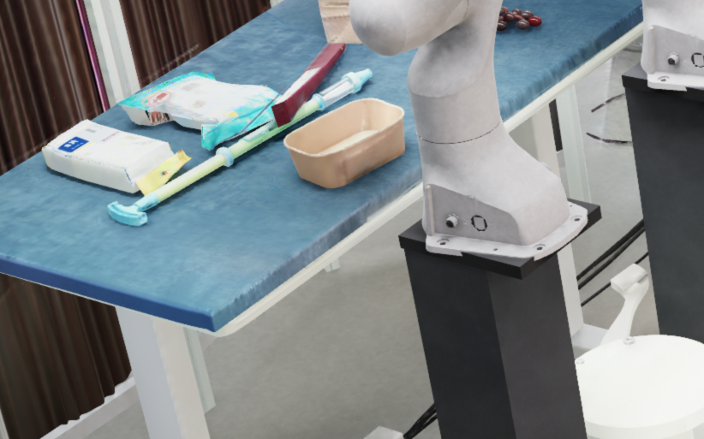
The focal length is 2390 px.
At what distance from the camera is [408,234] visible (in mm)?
3116

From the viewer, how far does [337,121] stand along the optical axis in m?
3.41

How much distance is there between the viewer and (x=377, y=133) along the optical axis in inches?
130.35

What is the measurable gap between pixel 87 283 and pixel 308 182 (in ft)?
1.15

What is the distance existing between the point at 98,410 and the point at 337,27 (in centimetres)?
81.1

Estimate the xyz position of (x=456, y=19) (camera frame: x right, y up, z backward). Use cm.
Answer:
(13.0, 24.8, -295.4)

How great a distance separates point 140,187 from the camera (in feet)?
11.13

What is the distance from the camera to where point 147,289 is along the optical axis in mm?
3150

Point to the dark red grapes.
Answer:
(516,13)

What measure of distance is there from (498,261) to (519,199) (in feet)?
0.27

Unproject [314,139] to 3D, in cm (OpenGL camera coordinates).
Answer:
(-5.3, 11.4, -338.8)

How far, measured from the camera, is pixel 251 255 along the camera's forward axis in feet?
10.44

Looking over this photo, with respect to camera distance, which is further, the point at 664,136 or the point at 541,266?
the point at 664,136

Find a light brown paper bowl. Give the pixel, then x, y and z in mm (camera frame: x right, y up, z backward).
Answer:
(356, 127), at (7, 131, -3427)

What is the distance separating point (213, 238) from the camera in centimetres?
324.5

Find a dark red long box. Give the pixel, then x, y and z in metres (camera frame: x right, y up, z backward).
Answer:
(319, 69), at (-0.050, 0.226, -3.596)

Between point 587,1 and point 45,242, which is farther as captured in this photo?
point 587,1

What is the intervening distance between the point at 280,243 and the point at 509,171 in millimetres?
351

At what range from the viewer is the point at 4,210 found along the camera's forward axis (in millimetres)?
3439
